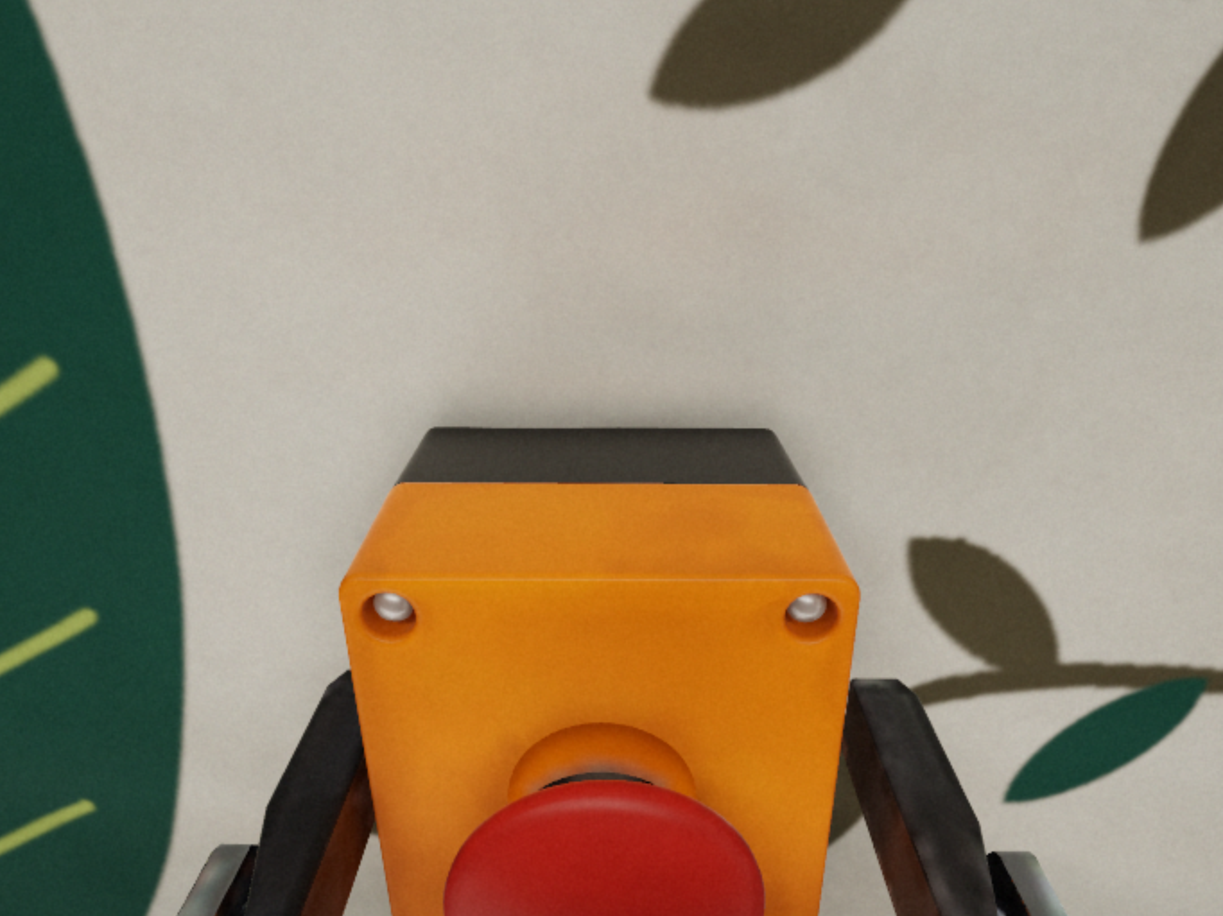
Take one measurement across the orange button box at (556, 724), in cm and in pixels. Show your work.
Physical size ≈ 7.1 cm
Opposite edges: (360, 724), (844, 724)
Apparent size = 844 - 360 = 484 px
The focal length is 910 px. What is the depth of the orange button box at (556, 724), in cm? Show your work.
Distance = focal length × physical size / apparent size = 910 × 7.1 / 484 = 13.3 cm
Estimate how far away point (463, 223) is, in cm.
16.0
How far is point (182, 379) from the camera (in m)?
0.173
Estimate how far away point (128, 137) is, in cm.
15.5
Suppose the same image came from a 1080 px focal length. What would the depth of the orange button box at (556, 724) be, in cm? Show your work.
Distance = focal length × physical size / apparent size = 1080 × 7.1 / 484 = 15.8 cm
